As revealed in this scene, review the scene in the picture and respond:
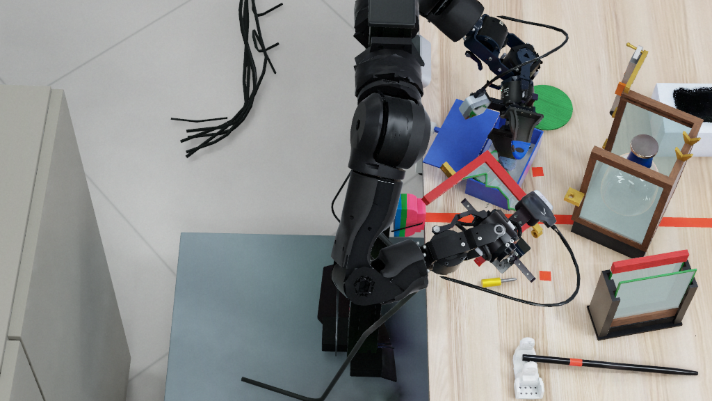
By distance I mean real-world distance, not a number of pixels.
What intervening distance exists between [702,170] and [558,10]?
0.444 metres

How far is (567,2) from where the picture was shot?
2716mm

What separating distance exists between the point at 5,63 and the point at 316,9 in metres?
0.817

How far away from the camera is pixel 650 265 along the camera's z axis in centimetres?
221.6

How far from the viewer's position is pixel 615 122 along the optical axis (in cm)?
235.7

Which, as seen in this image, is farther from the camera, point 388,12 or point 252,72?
point 252,72

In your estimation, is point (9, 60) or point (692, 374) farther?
point (9, 60)

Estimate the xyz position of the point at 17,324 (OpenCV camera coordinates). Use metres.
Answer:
(-0.486, 0.177, 1.970)

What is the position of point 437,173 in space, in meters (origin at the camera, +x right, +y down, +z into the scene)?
(0.148, -0.049, 2.487)

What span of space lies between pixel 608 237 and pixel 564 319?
0.558 feet

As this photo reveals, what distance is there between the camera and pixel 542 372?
89.68 inches

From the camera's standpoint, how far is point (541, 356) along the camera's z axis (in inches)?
88.87

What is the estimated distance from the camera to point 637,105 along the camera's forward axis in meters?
2.287

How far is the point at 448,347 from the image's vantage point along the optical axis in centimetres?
229.8

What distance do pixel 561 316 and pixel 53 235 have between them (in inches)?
33.74

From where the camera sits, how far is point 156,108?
11.292 feet
